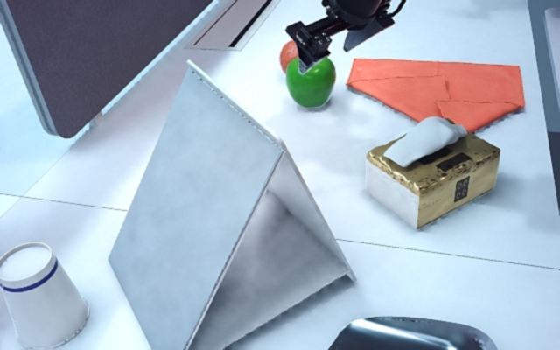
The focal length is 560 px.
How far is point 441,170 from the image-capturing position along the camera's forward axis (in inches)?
25.66

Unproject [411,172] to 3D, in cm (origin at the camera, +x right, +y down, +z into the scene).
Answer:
(15.2, -0.3, 65.1)

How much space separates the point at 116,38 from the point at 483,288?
696 millimetres

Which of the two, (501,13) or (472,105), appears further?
(501,13)

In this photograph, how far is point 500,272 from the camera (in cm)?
60.2

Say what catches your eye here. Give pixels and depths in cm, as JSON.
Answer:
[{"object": "paper cup", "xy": [33, 272], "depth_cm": 53.9}, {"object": "orange cloth", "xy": [409, 80], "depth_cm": 93.2}, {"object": "gold tissue box", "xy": [431, 166], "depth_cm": 66.0}, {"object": "grey folded board", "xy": [180, 268], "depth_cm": 54.1}]

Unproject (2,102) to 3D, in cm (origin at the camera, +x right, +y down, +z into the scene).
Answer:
(-50.4, -13.1, 102.4)

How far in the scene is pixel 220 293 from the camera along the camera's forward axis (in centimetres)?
59.5

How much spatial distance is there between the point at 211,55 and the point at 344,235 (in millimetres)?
582

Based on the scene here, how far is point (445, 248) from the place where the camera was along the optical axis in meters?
0.637

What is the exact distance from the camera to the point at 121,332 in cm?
57.9

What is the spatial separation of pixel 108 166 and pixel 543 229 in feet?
1.924

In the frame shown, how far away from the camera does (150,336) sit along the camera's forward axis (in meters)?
0.561

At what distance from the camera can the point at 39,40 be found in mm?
775

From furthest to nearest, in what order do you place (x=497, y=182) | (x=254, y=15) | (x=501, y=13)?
(x=254, y=15) > (x=501, y=13) > (x=497, y=182)

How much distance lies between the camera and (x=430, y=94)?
2.950ft

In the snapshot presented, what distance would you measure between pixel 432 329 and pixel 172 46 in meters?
0.844

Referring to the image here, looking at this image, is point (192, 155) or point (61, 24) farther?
point (61, 24)
